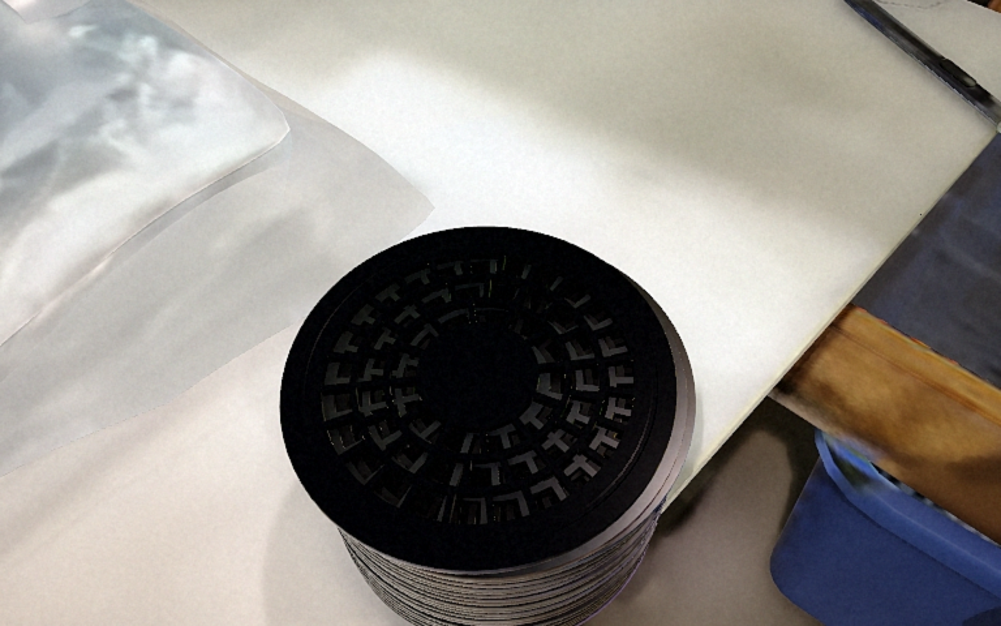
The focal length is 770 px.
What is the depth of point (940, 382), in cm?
33.8
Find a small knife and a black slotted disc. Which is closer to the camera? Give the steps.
Small knife: at (953, 81), depth ≈ 34.1 cm
Black slotted disc: at (488, 367), depth ≈ 19.5 cm
Comparison: 19.5 < 34.1
Closer to the camera: black slotted disc
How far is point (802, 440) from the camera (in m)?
0.682
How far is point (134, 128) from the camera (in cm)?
25.6
